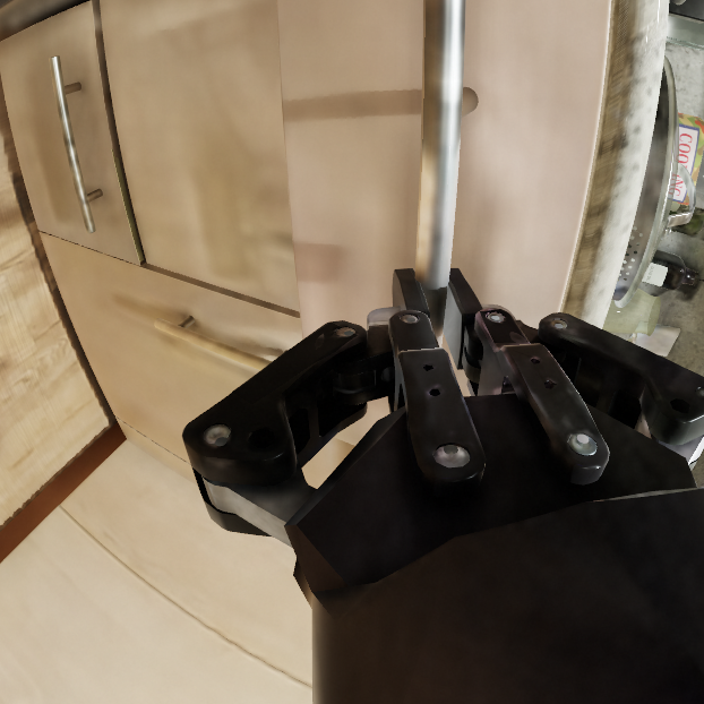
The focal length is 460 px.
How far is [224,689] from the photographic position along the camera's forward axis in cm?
53.6

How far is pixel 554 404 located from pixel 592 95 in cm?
10.2

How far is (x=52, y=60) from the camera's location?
316mm

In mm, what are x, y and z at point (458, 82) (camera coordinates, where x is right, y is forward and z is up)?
(30, 109, 74)

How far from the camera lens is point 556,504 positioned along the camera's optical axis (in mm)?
74

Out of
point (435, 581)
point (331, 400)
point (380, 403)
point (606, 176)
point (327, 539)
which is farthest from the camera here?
point (380, 403)

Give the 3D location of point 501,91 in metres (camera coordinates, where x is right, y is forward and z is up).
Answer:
(0.051, 0.130, 0.086)

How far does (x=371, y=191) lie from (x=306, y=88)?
0.051 m

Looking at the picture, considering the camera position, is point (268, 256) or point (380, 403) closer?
point (380, 403)

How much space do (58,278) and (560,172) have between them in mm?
740

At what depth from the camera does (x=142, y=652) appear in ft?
1.861

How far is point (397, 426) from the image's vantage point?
0.314 feet

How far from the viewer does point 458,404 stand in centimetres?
9.0

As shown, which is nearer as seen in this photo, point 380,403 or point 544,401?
point 544,401

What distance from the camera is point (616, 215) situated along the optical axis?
200 mm

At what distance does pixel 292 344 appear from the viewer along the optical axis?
428 mm

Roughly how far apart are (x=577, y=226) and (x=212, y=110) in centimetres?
29.4

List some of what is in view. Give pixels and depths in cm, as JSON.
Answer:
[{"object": "cabinet door", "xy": [58, 678], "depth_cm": 50.4}, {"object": "drawer", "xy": [75, 169], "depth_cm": 39.5}]
